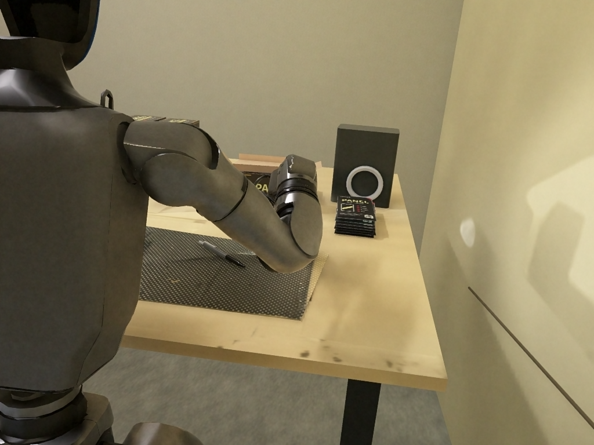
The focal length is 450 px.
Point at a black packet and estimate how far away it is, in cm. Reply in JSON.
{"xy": [351, 211], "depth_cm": 103.3}
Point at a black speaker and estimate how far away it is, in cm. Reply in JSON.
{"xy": [367, 162], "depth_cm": 117.9}
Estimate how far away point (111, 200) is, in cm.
43.7
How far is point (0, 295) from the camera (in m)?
0.439
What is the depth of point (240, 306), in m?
0.688
